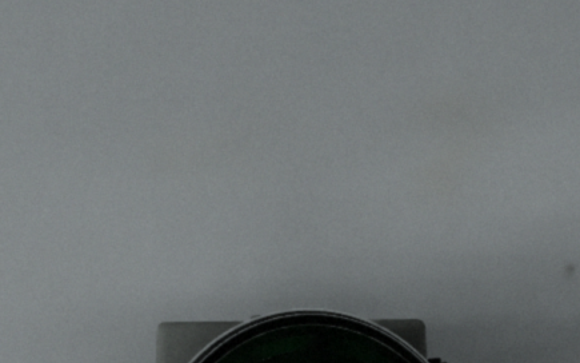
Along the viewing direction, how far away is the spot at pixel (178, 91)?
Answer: 19 centimeters
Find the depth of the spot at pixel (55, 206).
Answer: 18 centimeters
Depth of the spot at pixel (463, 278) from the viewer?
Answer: 18 centimeters
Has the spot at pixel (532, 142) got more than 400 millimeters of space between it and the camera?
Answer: no
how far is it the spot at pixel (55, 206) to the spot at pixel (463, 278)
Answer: 7 centimeters
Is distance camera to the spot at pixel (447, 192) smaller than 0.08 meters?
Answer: no
